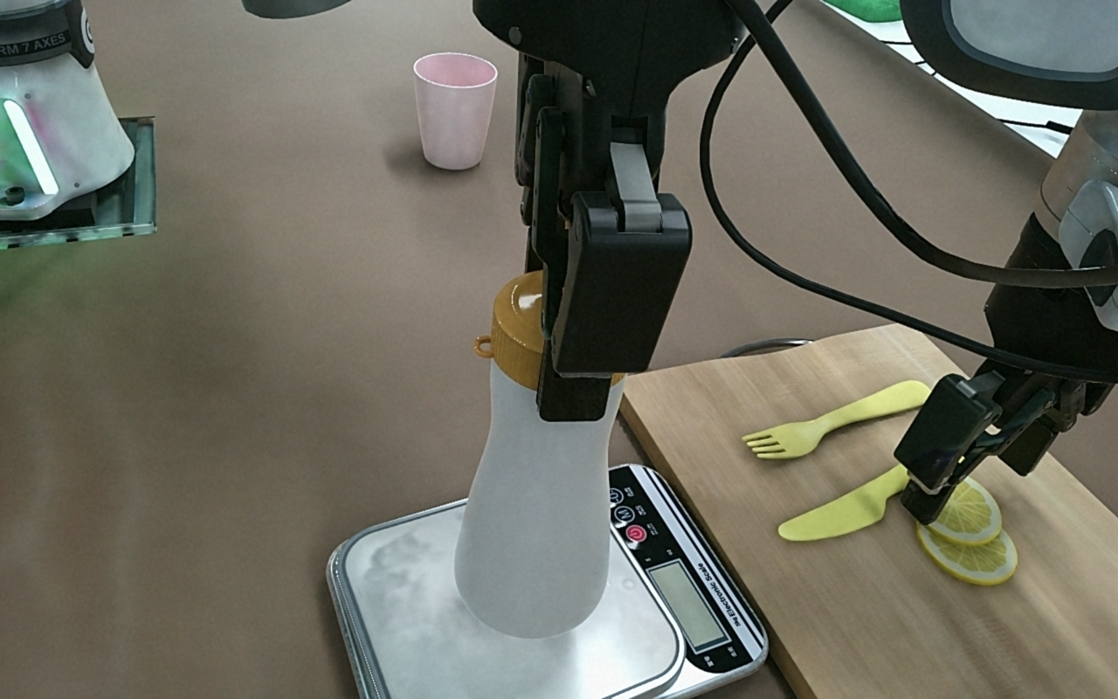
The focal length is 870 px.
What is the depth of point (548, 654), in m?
0.415
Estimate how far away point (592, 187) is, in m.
0.232
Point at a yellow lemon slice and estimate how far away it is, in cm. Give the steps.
Pixel: (983, 558)
Edge pixels: (924, 551), (1017, 557)
Size in pixels = √((1017 - 924)² + (557 - 551)²) = 93 px
Real size ≈ 5.5 cm
Depth = focal length · real size / size in pixels = 870 · 5.5 / 93 = 51.5 cm
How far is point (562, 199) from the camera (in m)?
0.260
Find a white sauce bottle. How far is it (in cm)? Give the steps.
Pixel: (530, 527)
Edge pixels: (469, 494), (610, 510)
Size in pixels = √((610 - 469)² + (510 - 494)²) = 142 px
Real size ≈ 5.9 cm
Depth = focal length · real size / size in pixels = 870 · 5.9 / 142 = 36.1 cm
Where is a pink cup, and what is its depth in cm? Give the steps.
Pixel: (460, 98)
Edge pixels: (455, 53), (455, 169)
Size in pixels = 169 - 53 = 116 px
Real size ≈ 10.7 cm
Depth = focal length · real size / size in pixels = 870 · 10.7 / 116 = 80.2 cm
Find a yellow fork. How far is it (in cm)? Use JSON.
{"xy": [802, 443], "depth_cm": 56.1}
